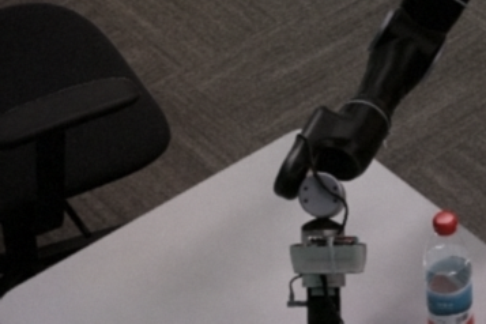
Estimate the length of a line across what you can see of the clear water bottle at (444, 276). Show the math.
Real span ≈ 6.3 cm
Edge pixels: (424, 277), (472, 275)
Apparent span = √((472 − 424)² + (277 − 275)²) = 48 px
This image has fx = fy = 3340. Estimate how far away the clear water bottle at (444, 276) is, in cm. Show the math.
Distance = focal length × real span / apparent span = 3340 × 6.3 / 48 = 438.4 cm
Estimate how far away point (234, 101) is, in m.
6.09
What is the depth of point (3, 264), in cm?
558.0
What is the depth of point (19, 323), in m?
4.57
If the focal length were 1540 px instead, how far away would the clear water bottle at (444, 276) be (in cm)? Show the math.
Distance = focal length × real span / apparent span = 1540 × 6.3 / 48 = 202.1 cm
